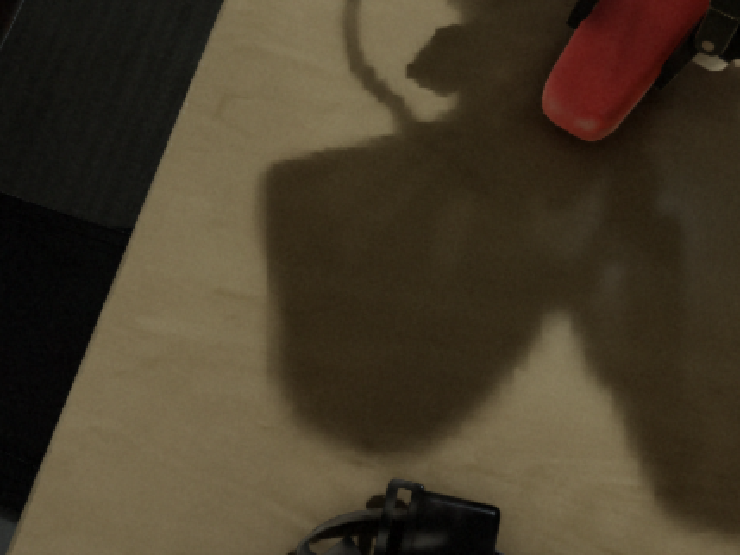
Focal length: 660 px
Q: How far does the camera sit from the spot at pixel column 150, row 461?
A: Around 273 millimetres.
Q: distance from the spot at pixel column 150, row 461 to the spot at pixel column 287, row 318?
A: Around 79 millimetres.
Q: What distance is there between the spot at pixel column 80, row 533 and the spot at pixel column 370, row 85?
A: Around 225 millimetres.
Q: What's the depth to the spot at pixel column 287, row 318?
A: Around 284 millimetres.
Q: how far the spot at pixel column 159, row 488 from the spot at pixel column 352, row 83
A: Around 194 millimetres.
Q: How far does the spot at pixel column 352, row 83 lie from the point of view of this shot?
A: Around 308 millimetres.
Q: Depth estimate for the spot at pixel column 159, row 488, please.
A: Around 270 millimetres.
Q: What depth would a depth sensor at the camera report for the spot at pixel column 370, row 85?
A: Around 307 millimetres.
